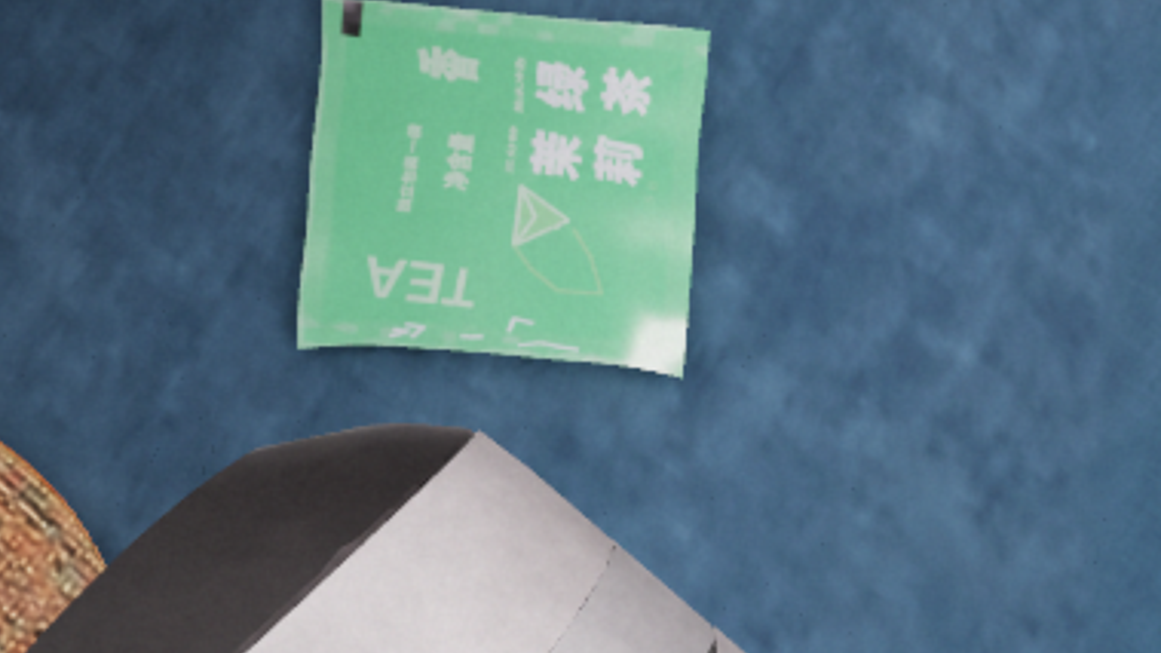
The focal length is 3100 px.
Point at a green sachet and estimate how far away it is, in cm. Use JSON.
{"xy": [415, 234], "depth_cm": 76.2}
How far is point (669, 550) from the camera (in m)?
0.766
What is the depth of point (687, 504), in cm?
76.7
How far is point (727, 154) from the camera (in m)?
0.776
